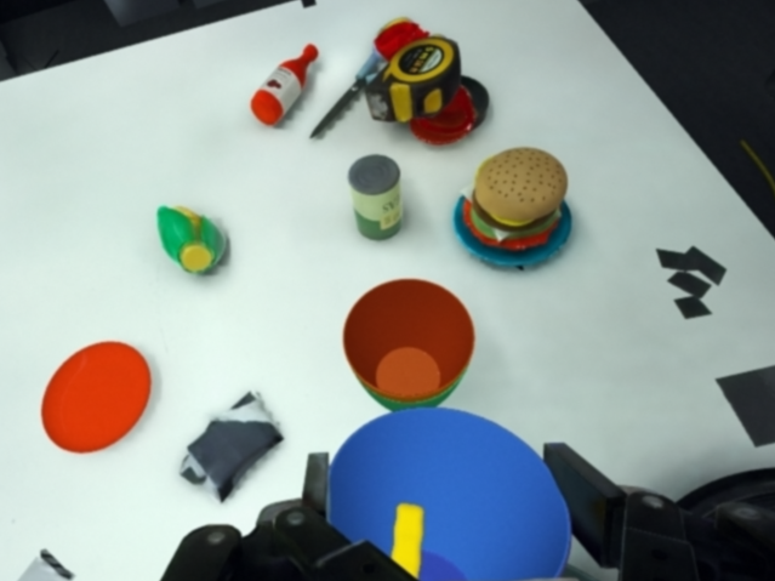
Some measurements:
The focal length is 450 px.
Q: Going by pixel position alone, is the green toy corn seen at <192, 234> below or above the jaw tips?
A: Above.
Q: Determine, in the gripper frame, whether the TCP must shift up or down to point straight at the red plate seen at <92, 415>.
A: Down.
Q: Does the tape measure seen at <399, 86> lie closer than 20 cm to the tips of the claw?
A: No.
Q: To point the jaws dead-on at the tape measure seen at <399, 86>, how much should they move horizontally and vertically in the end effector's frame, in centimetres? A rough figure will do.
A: 2 cm right / 22 cm up.
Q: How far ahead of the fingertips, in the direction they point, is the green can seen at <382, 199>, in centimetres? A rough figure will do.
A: 23 cm.
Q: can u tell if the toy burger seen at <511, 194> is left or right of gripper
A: Right.
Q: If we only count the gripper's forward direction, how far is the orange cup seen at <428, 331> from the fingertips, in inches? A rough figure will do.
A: 6 in.
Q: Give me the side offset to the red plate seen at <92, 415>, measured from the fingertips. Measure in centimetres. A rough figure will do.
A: 24 cm left.
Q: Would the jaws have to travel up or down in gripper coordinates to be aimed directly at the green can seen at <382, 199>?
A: Up.
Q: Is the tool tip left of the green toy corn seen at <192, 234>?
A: No.
